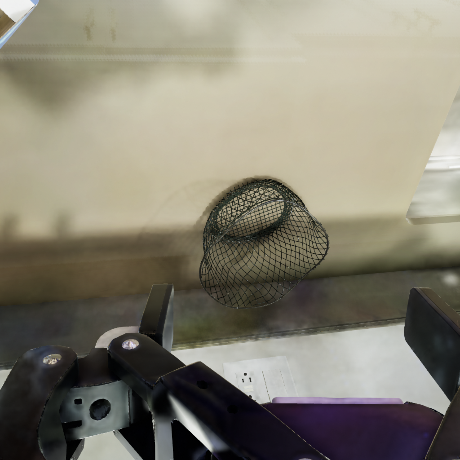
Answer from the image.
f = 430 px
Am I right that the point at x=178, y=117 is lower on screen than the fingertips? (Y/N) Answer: N.
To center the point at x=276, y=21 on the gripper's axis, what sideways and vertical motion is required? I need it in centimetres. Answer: 4.8 right / 15.7 up
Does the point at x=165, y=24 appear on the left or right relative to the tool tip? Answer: left
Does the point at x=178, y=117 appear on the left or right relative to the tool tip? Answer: left
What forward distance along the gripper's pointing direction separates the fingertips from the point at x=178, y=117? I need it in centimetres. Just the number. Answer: 43.9
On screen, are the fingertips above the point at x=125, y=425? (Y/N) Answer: Y.
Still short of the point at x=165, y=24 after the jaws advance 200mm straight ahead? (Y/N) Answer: Y.
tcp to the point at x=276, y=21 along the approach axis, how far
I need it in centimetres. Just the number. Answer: 41.2
